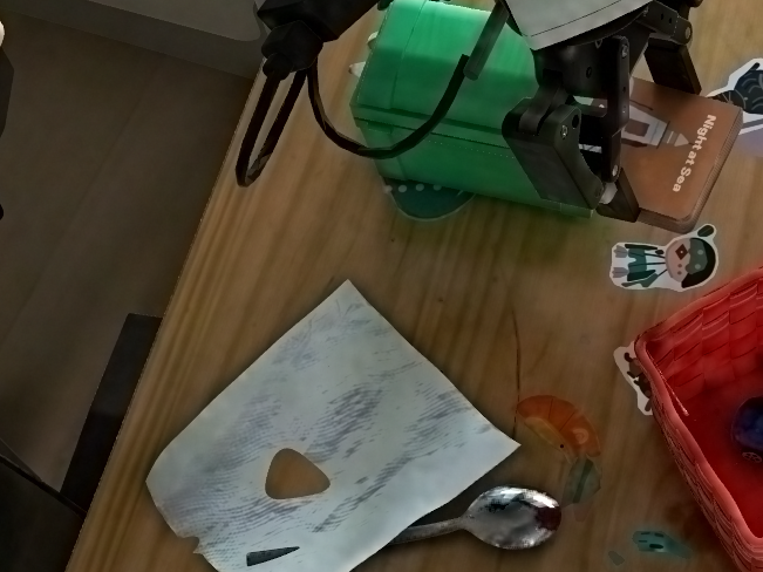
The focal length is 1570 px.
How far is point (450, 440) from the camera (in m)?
0.826
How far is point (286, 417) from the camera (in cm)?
84.2
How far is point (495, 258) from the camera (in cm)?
88.7
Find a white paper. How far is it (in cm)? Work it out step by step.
Position in the image: (203, 483)
Opposite edges: (212, 565), (431, 363)
Apparent size = √((431 − 212)² + (565 − 363)²) = 298 px
Actual size ≈ 15.4 cm
Distance from the camera = focal length × actual size / apparent size = 1570 × 15.4 / 298 = 81.1 cm
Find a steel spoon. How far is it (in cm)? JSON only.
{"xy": [505, 509], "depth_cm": 79.7}
